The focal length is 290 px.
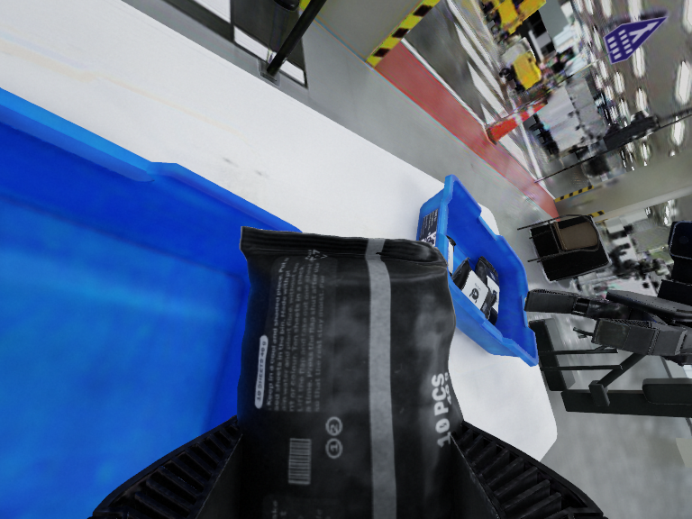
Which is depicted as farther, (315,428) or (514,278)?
(514,278)

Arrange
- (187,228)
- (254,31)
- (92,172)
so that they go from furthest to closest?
(254,31)
(187,228)
(92,172)

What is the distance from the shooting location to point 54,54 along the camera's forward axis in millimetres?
222

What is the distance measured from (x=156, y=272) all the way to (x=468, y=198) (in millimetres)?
503

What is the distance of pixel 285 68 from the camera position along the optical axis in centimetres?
160.6

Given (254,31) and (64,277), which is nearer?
(64,277)

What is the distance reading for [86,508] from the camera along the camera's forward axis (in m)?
0.17

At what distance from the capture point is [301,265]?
102mm

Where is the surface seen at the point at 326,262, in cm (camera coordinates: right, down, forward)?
(-0.7, 0.1, 10.4)

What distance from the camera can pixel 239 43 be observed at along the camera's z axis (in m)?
1.42

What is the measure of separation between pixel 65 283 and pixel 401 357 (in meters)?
0.22

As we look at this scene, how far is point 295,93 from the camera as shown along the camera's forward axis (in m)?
1.60

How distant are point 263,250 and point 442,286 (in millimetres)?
69

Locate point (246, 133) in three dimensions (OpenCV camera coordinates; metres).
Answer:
(-0.112, -0.141, 0.326)

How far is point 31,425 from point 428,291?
0.743ft

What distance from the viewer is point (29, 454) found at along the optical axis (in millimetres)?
157

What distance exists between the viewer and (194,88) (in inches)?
11.69

